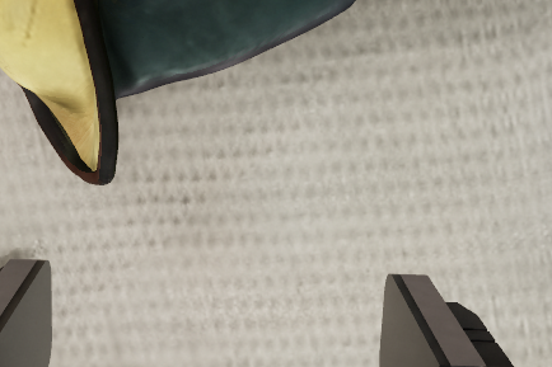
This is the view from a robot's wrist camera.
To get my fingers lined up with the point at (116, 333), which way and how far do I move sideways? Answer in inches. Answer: left 2.2 in
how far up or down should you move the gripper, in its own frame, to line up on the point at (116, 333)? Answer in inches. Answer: down 4.9 in
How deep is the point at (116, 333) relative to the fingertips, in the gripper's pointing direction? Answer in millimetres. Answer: 245 mm
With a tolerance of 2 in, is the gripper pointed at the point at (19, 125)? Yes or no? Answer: no
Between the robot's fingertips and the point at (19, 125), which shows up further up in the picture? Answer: the point at (19, 125)
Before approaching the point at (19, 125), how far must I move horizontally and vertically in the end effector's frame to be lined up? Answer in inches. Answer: left 4.0 in, then down 0.6 in
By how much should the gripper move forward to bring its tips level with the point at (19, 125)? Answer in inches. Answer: 9.8 in
